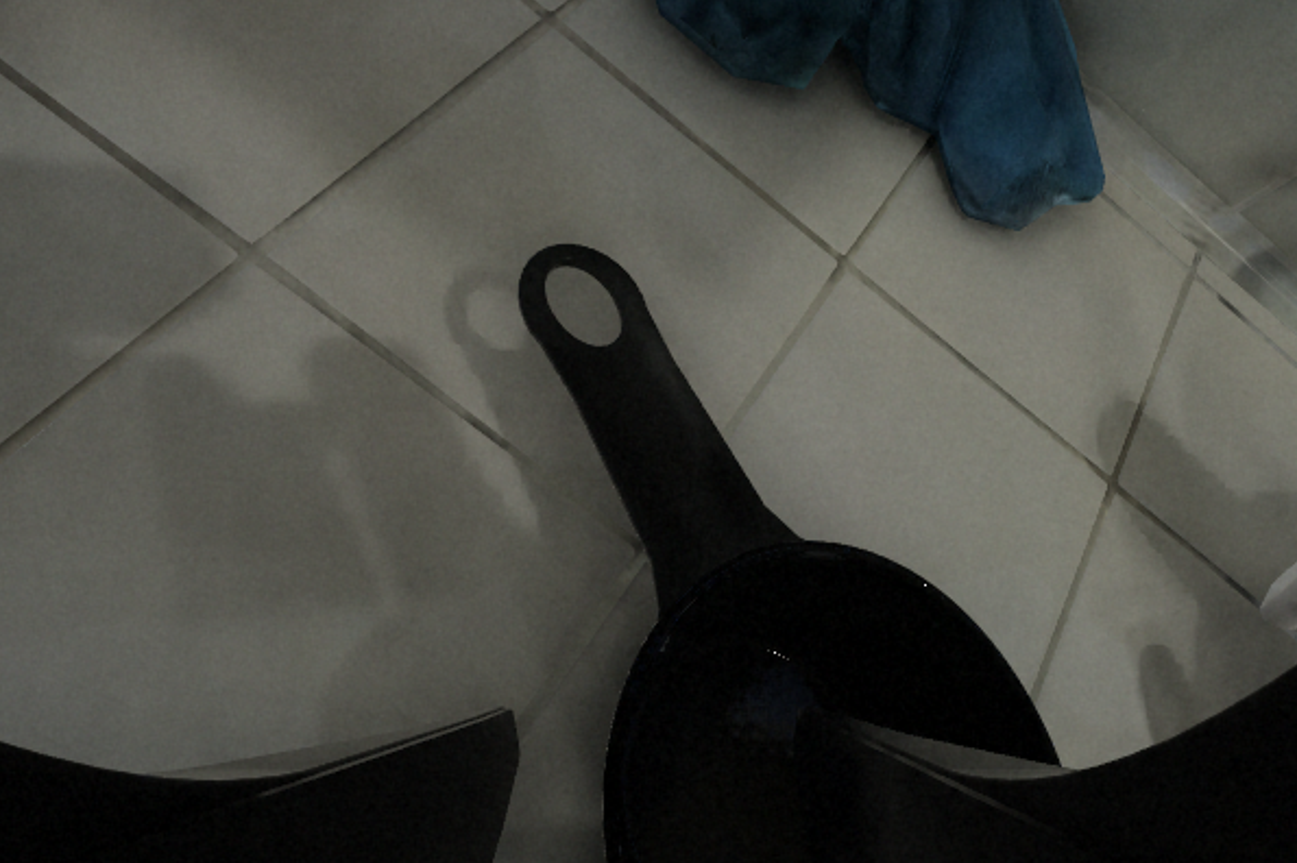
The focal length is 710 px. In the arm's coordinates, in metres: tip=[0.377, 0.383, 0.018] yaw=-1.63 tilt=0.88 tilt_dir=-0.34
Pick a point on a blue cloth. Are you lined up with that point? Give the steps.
Blue cloth: pixel (951, 64)
Going straight down, the gripper lands at: (623, 726)
Offset right in the picture ≈ 0.105 m
Offset up in the picture ≈ 0.206 m
Picture right, in the arm's axes = (cos(yaw), sin(yaw)) = (cos(-1.63), sin(-1.63)) = (-0.059, -0.998)
Picture up, in the arm's axes = (-sin(yaw), cos(yaw)) = (0.998, -0.059)
Move = offset right * picture right + offset up * picture up = 0.105 * (-0.059, -0.998) + 0.206 * (0.998, -0.059) = (0.199, -0.117) m
New position = tip + move = (0.377, 0.383) + (0.199, -0.117) = (0.576, 0.266) m
Distance to move = sqrt(0.199^2 + (-0.117)^2) = 0.231 m
Lined up (within 0.02 m)? 0.231 >= 0.02, so no
